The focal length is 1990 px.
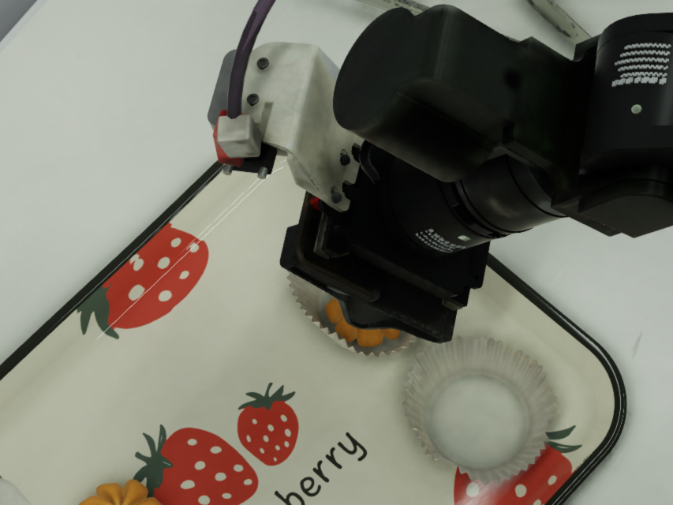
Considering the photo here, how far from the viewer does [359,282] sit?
37.28 inches

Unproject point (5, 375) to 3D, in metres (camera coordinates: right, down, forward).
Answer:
(-0.176, 0.065, 1.062)

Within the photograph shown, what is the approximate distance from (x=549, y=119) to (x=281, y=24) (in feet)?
1.179

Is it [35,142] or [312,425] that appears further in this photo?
[35,142]

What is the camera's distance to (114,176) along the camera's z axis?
44.50 inches

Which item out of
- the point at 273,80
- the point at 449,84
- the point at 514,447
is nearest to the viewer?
the point at 449,84

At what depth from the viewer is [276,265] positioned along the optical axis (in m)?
1.104

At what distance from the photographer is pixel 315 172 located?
35.85 inches

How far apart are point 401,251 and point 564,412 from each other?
0.180m

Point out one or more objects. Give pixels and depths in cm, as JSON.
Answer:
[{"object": "white paper cup", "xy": [429, 385], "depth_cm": 106.6}]

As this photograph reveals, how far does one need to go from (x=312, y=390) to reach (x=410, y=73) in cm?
29.9

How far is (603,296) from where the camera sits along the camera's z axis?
1.102 metres

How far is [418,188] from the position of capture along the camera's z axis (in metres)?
0.912

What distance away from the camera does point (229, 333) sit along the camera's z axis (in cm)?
108.7

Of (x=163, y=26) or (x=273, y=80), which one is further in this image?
(x=163, y=26)

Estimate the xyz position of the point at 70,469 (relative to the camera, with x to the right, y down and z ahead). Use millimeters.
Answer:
(-141, 115, 1056)

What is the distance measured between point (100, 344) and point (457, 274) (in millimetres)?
228

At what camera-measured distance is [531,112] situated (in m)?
0.836
